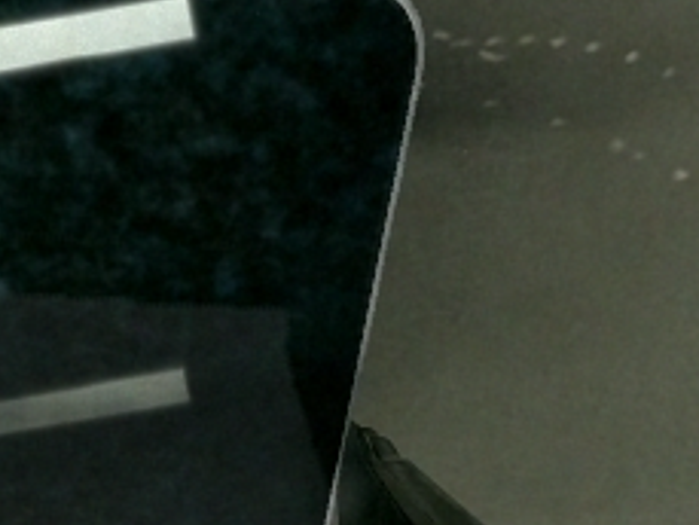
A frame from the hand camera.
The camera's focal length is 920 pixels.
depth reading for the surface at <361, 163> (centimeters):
11.8
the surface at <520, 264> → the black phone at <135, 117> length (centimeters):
13.3
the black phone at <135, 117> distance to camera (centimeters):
10.8
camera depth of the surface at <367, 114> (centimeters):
11.4
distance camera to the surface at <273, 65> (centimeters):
10.8
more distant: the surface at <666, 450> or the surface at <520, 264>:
surface at <666, 450>
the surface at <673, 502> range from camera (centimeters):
27.9
